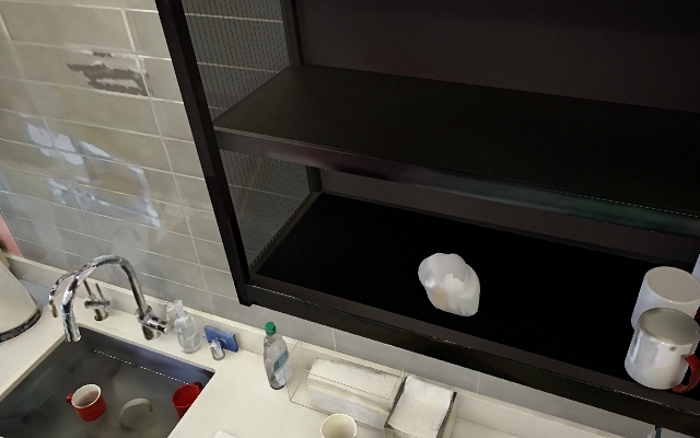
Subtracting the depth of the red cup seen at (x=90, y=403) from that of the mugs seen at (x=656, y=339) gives -3.5 feet.
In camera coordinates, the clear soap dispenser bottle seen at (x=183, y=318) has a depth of 5.9 feet.
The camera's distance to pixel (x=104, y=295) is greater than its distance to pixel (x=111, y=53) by 2.1 feet.
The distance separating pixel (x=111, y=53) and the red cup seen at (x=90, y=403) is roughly 3.7 feet.
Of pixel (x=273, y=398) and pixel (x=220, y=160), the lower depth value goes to pixel (x=220, y=160).
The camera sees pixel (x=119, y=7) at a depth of 4.2 feet.
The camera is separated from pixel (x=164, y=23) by 2.7 feet.
